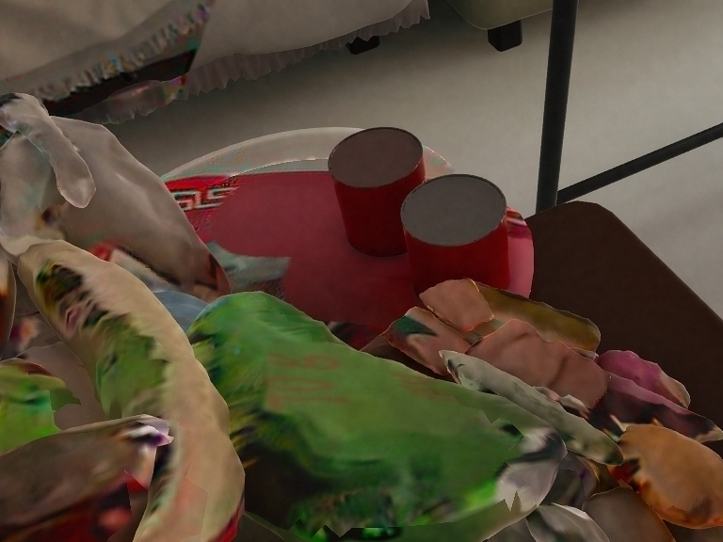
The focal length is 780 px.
Q1. Can you tell how far the long curved cream roll at (120, 368) is from the camera? A rough figure will do.
A1. Around 35 cm.

Q2. Which is the far one, the surface at (328, 485) or the surface at (646, 362)?
A2. The surface at (646, 362).

Q3. What's the range from the camera to the surface at (561, 134)? A rough figure will do.
A3. Around 89 cm.

Q4. What's the camera's distance to the surface at (433, 392)? A rough figure will do.
A4. Around 34 cm.

